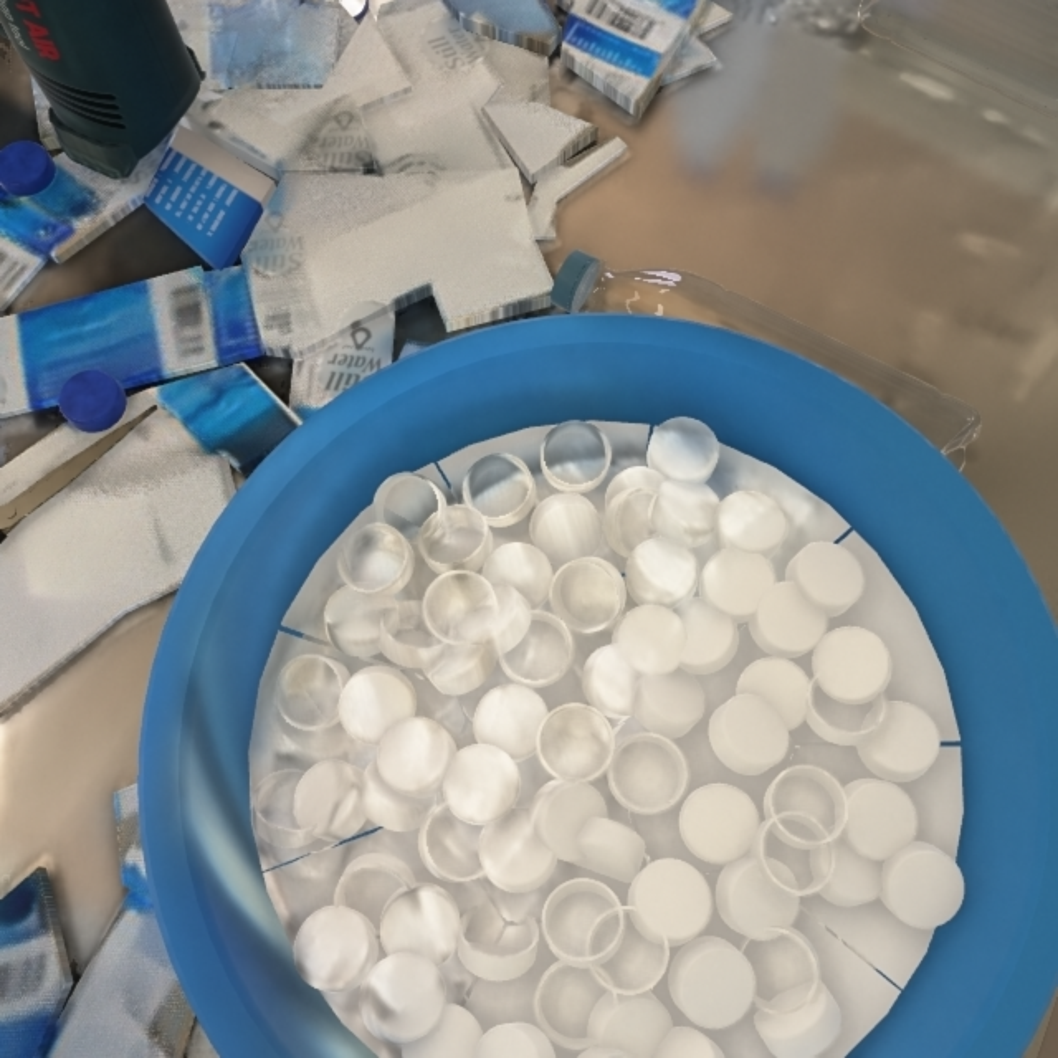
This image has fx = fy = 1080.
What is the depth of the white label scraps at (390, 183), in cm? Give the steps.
Actual size: about 18.1 cm
Endpoints: (249, 237), (570, 115)
Size in the image = sqrt((570 - 249)^2 + (237 - 115)^2) = 343 px
Depth = focal length * actual size / size in the image = 1080 * 18.1 / 343 = 57.0 cm
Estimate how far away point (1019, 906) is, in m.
0.365
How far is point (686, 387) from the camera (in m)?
0.447
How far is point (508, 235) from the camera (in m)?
0.552
